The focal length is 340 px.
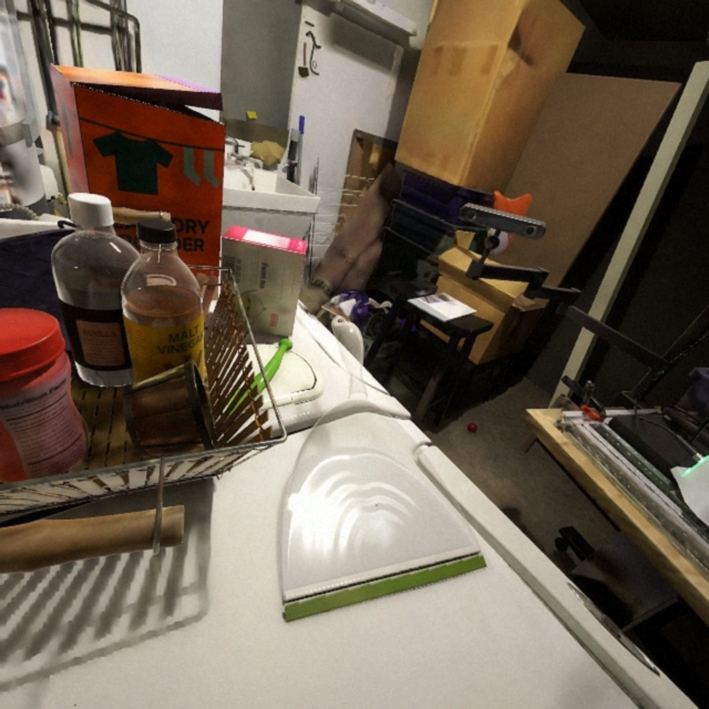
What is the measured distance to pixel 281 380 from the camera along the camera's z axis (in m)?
0.47

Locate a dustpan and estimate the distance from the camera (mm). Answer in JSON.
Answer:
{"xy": [349, 463], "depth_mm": 395}

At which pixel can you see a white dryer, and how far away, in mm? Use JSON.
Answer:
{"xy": [506, 540], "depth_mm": 400}

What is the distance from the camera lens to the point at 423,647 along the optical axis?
0.891 feet

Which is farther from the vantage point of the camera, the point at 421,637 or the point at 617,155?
the point at 617,155

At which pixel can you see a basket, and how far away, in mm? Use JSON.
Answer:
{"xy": [149, 527], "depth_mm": 158}

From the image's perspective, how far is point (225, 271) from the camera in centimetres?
49.5

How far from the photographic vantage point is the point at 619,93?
1.54 meters

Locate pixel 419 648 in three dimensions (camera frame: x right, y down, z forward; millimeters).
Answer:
(51, 231, 270)

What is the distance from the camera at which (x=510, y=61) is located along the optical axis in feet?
4.89

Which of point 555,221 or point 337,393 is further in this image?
point 555,221

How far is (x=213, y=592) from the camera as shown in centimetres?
26.3

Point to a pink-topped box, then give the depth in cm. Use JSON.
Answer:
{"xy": [254, 263], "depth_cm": 49.4}

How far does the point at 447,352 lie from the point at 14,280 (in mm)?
1354

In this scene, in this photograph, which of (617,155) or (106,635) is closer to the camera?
(106,635)

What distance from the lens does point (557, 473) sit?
1.85 meters

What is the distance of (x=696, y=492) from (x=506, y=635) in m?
0.47

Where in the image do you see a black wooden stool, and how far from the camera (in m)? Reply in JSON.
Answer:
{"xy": [479, 325], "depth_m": 1.471}

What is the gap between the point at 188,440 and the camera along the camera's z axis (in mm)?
282

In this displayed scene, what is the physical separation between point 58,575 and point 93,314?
209mm

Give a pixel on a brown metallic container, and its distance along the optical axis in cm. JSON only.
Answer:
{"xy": [171, 409], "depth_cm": 27.5}

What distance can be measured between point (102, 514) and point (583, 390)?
866 millimetres

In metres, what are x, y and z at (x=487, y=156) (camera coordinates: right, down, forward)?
(0.677, -1.003, 1.749)
